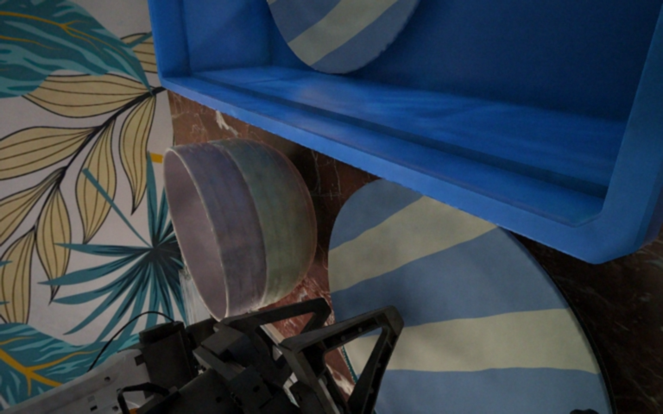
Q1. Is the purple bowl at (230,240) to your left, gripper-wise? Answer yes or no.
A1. Yes

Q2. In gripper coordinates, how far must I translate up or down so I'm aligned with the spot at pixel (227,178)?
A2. 3.0 cm down

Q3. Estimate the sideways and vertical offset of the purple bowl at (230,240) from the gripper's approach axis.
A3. 7.2 cm to the left, then 6.5 cm down

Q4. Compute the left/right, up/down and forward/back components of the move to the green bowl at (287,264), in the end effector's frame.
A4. 3.4 cm to the left, then 9.9 cm down, then 22.9 cm forward

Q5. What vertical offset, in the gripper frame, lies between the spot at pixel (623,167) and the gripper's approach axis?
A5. 5.6 cm up

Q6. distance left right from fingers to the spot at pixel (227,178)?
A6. 7.6 cm to the left

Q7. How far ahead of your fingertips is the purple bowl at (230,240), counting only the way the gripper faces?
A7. 20.9 cm

